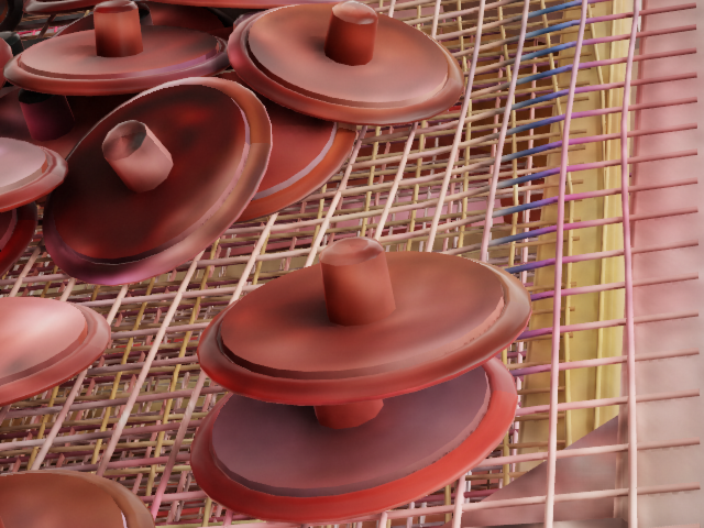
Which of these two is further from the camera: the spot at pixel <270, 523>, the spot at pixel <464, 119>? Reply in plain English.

The spot at pixel <464, 119>.

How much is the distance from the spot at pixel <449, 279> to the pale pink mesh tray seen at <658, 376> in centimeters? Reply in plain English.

Around 4.8 centimeters, point to point.

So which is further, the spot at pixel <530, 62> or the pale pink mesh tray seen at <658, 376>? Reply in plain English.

It would be the spot at pixel <530, 62>.

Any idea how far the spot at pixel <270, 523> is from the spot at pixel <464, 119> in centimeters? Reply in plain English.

About 19.4 centimeters, straight-line.

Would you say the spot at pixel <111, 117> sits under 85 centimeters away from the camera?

Yep.

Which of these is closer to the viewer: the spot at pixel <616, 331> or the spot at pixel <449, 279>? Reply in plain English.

Should be the spot at pixel <449, 279>.

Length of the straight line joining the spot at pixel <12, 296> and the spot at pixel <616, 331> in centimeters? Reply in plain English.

Close to 16.8 centimeters.

